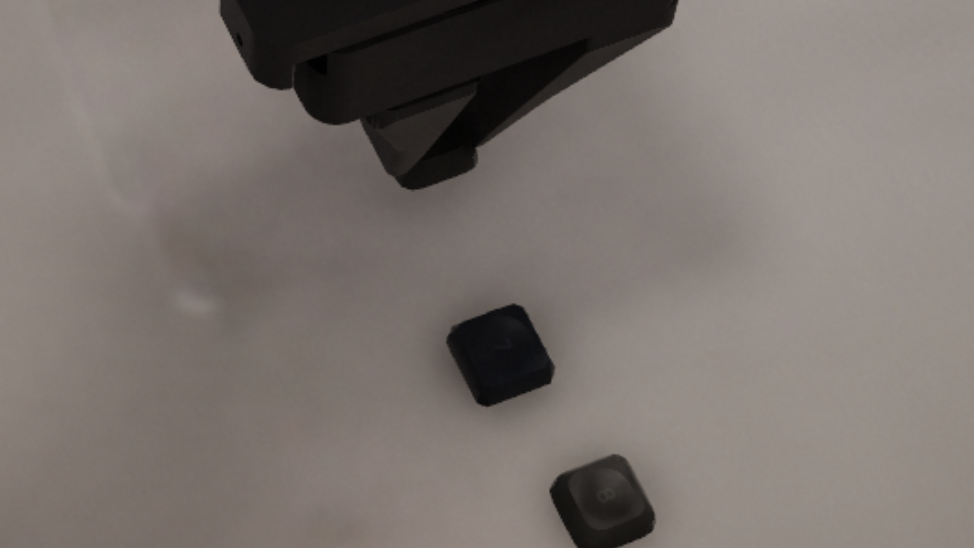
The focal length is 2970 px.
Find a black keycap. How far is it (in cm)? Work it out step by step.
Pixel: (587, 510)
Edge pixels: (582, 463), (622, 543)
Size in pixels = √((622 − 582)² + (543 − 463)²) = 89 px
Real size ≈ 1.8 cm
Distance from the camera = focal length × real size / size in pixels = 2970 × 1.8 / 89 = 60.1 cm
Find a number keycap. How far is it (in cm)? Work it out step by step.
Pixel: (491, 372)
Edge pixels: (480, 314), (520, 395)
Size in pixels = √((520 − 480)² + (395 − 314)²) = 90 px
Real size ≈ 1.9 cm
Distance from the camera = focal length × real size / size in pixels = 2970 × 1.9 / 90 = 62.7 cm
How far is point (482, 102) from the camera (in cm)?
57.5
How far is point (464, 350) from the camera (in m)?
0.61
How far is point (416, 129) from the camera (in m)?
0.53
